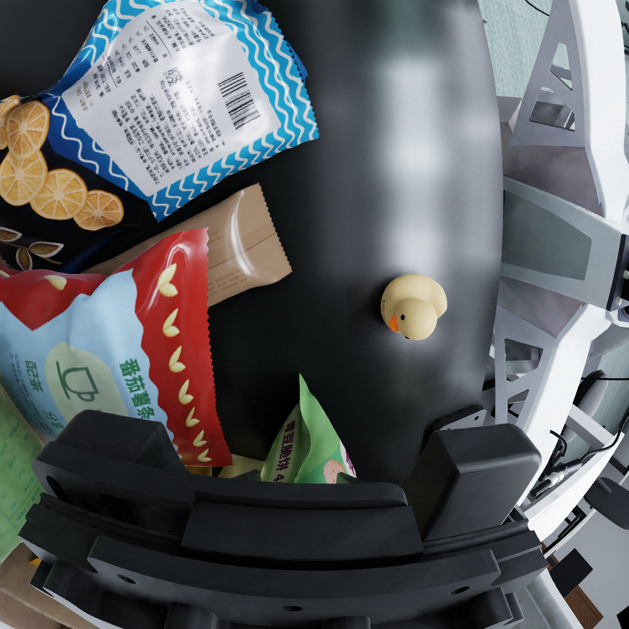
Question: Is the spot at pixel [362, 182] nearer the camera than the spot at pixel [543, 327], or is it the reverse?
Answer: The spot at pixel [362, 182].

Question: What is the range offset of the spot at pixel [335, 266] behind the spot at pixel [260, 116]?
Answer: 6.8 cm.

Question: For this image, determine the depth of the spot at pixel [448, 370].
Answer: 27.3 cm.

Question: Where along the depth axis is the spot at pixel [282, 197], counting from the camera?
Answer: 17.8 cm.

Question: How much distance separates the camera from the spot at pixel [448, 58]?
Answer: 16.3 cm.

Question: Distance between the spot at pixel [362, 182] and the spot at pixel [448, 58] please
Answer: 12.8 cm.

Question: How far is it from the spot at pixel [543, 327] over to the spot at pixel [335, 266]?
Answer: 34.3 cm.

